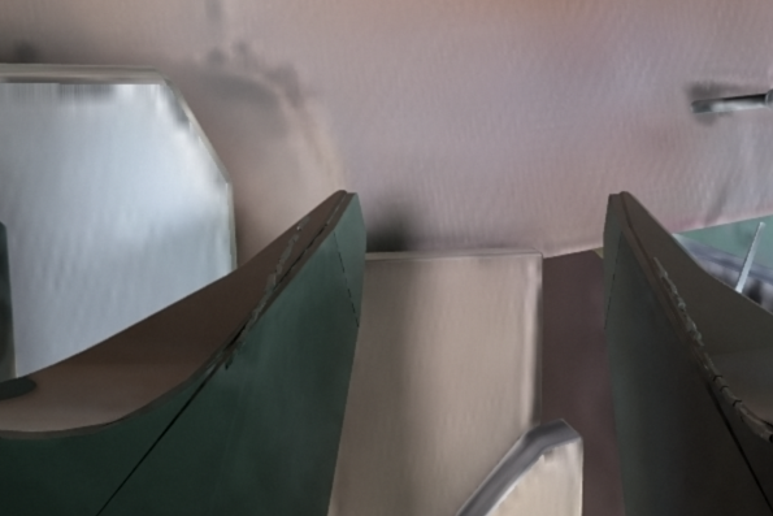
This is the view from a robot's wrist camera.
[request] Measured only along the gripper's pointing direction, how far away from the fingertips is the spot at pixel [370, 203]? Give it in cm.
[reply] The approach depth from the fingertips to the spot at pixel [370, 203] is about 5.6 cm.
[request] What's the along-axis gap between the gripper tips and the spot at pixel [548, 259]? Give it in cm.
[reply] Measured along the approach axis, the fingertips are short of the spot at pixel [548, 259] by 11.3 cm.
[request] Need depth of the spot at pixel [542, 437] from the camera. Give it in cm.
[reply] Along the camera's viewing axis, the spot at pixel [542, 437] is 25.9 cm out.
[request] How far to the left or right of where the gripper is pointing is the spot at pixel [548, 259]? Give it in cm.
[reply] Lining my fingers up with the spot at pixel [548, 259] takes a sideways move of 1.4 cm to the right.
[request] lateral delta fingertips to the spot at pixel [370, 203]
Give it in cm.
[reply] Taken left-right from the claw, the spot at pixel [370, 203] is located 3.0 cm to the left.
[request] You're trying to reach the spot at pixel [542, 437]. Move left or right?
[reply] Measured against the claw, the spot at pixel [542, 437] lies right.
